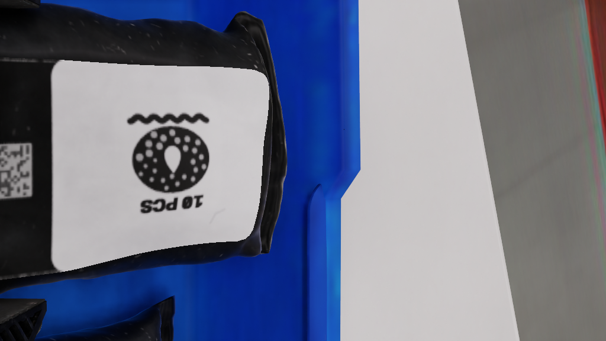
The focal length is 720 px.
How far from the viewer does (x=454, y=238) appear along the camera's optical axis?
1.519 ft

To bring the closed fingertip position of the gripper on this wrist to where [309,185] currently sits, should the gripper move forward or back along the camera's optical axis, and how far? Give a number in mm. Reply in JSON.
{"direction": "forward", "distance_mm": 91}

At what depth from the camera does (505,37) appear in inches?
75.72

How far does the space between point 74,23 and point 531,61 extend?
78.03 inches

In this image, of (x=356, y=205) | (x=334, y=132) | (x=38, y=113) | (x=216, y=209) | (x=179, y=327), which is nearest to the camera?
(x=38, y=113)

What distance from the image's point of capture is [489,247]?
1.613 ft

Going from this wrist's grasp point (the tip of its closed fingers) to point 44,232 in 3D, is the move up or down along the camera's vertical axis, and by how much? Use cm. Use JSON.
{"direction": "down", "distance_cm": 2.0}

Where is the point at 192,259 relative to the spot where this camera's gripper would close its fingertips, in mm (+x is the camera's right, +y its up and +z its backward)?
(44, -32, -25)

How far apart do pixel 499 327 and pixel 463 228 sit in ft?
0.280

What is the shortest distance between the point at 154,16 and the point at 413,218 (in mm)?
206

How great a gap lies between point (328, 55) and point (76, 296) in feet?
0.449

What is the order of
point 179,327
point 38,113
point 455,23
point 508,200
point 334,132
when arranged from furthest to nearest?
point 508,200, point 455,23, point 179,327, point 334,132, point 38,113

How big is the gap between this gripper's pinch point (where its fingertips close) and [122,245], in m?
0.038

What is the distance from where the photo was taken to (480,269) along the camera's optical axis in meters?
0.484

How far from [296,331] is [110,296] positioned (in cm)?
7.7

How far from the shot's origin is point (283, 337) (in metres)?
0.292

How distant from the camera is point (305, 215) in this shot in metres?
0.285

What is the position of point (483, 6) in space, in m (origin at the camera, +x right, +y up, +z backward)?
(0.466, 0.423, -1.848)

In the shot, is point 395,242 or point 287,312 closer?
point 287,312

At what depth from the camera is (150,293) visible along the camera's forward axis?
0.306 metres

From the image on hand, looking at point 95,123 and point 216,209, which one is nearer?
point 95,123

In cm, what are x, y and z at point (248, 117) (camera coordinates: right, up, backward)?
(-1.6, 1.6, -21.1)

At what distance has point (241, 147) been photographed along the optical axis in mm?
211

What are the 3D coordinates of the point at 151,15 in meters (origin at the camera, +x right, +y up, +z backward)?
(-0.064, 0.066, -0.304)

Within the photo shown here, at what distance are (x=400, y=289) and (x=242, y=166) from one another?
0.238m

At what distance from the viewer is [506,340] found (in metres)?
0.510

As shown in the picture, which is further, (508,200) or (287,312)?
(508,200)
